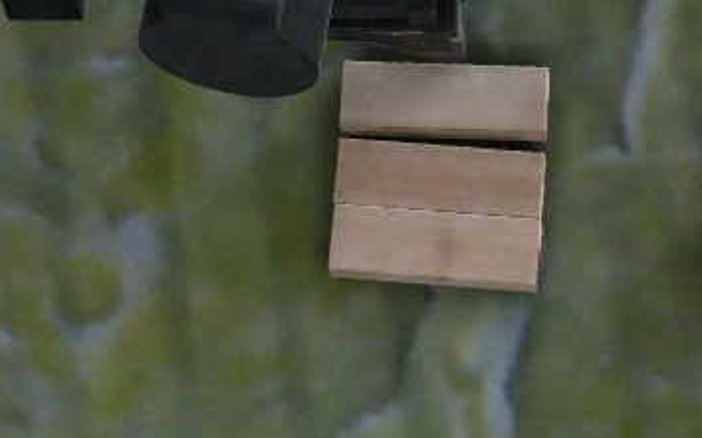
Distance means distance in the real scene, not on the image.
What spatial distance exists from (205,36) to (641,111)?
0.26 m

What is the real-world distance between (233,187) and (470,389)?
0.379 ft

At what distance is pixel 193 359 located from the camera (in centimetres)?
129.2

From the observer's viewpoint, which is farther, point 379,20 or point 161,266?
point 161,266

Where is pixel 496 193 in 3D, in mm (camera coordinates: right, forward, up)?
(52, 1281, 9)

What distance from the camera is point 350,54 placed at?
4.309ft

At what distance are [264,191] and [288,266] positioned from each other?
3.0 cm

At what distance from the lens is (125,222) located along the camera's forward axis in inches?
51.41

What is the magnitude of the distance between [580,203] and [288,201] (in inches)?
4.18

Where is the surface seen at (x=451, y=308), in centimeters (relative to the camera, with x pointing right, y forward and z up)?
(3.6, 128.9, -3.2)

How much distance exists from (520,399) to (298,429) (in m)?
0.08

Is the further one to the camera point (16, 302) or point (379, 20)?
point (16, 302)

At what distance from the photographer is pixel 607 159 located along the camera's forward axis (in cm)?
129.6

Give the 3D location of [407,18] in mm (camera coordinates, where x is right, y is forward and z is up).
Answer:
(19, 1213, 68)

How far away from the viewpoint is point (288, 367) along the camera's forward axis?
50.73 inches

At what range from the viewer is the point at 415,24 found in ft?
3.98

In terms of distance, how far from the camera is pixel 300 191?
4.275 feet

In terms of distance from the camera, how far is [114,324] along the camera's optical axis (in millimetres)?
1298

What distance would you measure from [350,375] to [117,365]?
8.4cm

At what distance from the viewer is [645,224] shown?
1290mm
